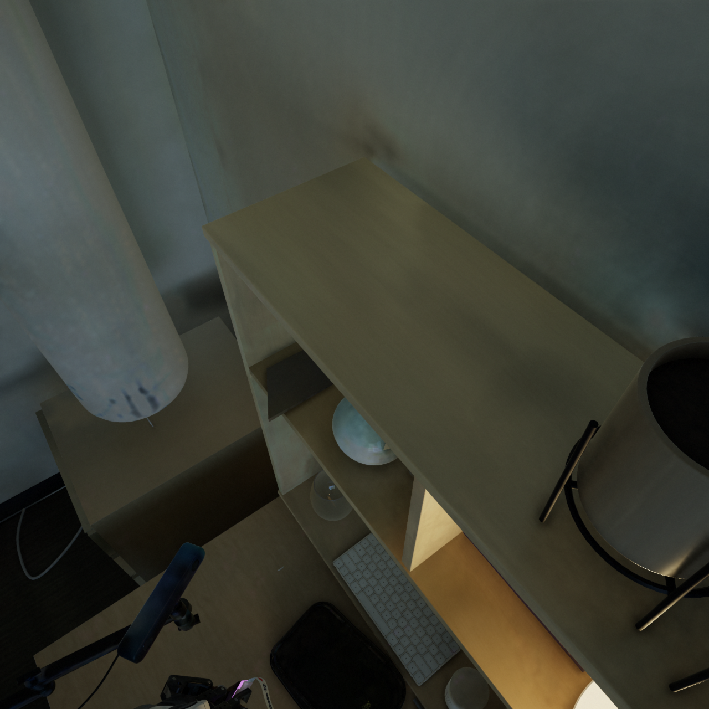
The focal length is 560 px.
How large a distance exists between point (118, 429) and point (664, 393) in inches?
54.10

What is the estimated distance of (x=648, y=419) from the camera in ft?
0.993

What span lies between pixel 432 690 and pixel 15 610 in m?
1.523

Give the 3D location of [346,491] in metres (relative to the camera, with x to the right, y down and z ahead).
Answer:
(-0.011, 0.186, 0.763)

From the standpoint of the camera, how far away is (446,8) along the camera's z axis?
22.50 inches

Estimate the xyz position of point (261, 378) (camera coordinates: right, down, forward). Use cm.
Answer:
(-14.7, 3.7, 88.8)

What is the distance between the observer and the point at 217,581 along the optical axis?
3.827ft

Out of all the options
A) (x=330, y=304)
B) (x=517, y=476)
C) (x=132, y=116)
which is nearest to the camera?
(x=517, y=476)

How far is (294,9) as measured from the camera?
798mm

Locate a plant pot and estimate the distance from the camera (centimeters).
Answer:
(664, 515), 31.6 centimeters

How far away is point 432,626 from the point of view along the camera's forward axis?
1.075m

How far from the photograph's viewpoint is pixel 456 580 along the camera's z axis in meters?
0.686

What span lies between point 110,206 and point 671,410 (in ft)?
3.154

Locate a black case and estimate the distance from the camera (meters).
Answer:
[340, 679], 1.013 meters

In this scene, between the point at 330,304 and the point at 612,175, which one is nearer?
the point at 612,175

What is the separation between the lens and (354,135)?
0.826m

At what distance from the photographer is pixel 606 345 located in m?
0.563

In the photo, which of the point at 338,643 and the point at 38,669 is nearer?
the point at 38,669

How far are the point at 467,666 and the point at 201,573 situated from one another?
22.01 inches
